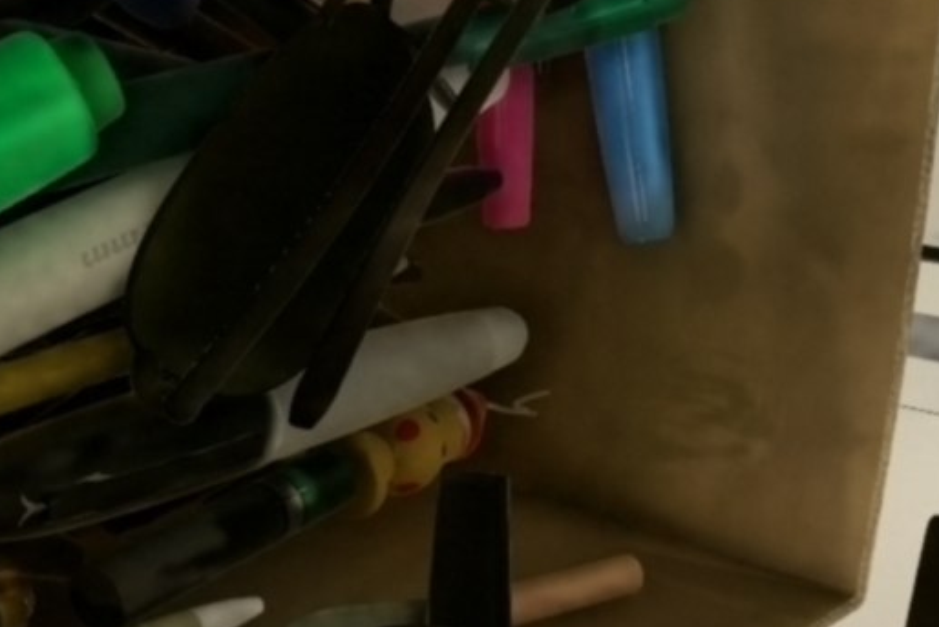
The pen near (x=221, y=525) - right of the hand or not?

No.

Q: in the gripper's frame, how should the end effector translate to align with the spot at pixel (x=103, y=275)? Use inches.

Jog 2.8 in to the left and 0.7 in up.

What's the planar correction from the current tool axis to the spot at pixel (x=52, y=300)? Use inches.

To center the spot at pixel (x=52, y=300) on the tool axis, the gripper moves 3.0 in to the left and 0.6 in up.

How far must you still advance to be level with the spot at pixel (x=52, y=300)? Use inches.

Roughly 1.6 in ahead of the tips.

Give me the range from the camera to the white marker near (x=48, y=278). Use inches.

8.0 in or so.

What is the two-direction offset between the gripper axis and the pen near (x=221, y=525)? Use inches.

The in-plane displacement from the gripper axis to the pen near (x=221, y=525) amounts to 2.5 in to the left and 1.2 in down.

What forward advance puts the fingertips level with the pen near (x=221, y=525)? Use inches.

Roughly 3.0 in.

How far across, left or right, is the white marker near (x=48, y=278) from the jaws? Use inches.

My estimate is 3.0 in to the left.

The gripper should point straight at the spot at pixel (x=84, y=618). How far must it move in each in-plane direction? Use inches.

3.2 in to the left and 1.5 in down should do it.

